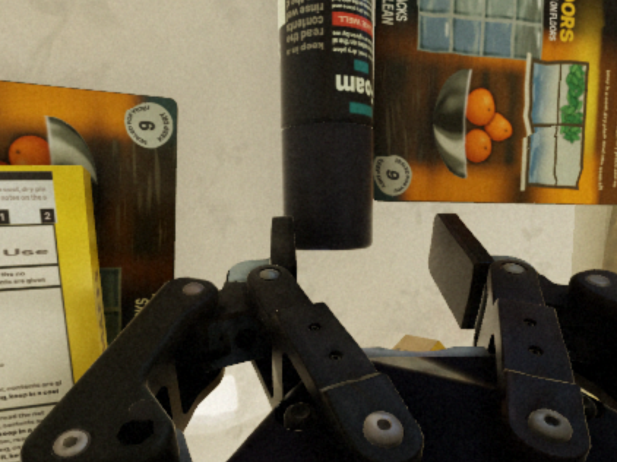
[INFO] fingertip-to-spot at (113, 135) displacement: 3.2in to the left; 1.4in up; 0.2in forward
[INFO] the spot at (298, 212) from gripper fingertips: 0.9in
[INFO] lateral move to align with the spot at (480, 51): 2.0in to the right
[INFO] gripper line to the spot at (480, 51), vertical (wrist cam): 2.2in up
